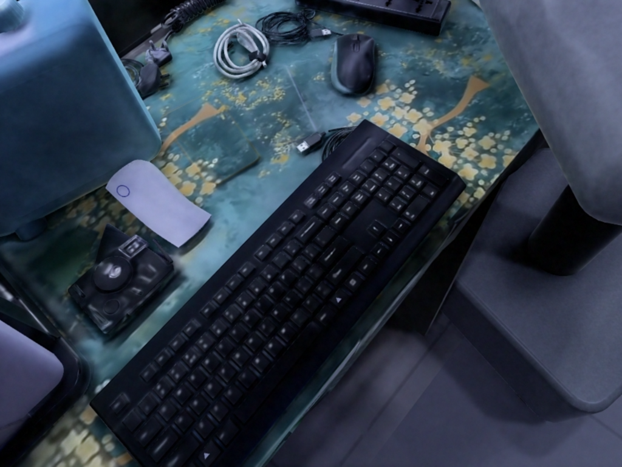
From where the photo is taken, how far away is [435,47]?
663mm

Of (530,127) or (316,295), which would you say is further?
(530,127)

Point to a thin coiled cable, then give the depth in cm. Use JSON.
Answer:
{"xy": [319, 33], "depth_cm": 68.3}

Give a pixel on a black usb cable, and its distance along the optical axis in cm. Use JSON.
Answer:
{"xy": [341, 137], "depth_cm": 58.6}

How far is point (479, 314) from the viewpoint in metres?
1.030

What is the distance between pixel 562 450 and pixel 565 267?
0.460 meters

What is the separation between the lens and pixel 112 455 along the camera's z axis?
44.3cm

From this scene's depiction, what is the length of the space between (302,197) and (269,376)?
20.0 cm

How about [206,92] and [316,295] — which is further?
[206,92]

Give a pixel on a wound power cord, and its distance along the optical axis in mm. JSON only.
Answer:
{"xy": [159, 54], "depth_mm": 678}

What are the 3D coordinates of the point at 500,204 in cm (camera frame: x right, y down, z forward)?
(46.5, -7.1, 113.1)

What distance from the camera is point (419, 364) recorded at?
48.15 inches

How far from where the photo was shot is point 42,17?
1.364ft

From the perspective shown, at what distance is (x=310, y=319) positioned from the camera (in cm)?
46.9

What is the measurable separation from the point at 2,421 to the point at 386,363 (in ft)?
3.157

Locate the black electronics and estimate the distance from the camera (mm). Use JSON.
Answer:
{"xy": [115, 269], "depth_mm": 513}

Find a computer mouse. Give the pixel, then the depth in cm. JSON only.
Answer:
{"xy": [360, 70], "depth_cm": 61.7}

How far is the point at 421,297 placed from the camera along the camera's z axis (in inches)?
42.07

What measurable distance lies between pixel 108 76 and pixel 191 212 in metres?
0.166

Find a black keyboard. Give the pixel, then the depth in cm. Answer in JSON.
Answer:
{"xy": [362, 224], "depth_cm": 51.0}

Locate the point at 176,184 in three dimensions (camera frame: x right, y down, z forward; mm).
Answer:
(-171, -62, 586)

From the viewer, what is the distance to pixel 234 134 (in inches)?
24.30

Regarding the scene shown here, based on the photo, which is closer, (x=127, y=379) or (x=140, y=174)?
(x=127, y=379)
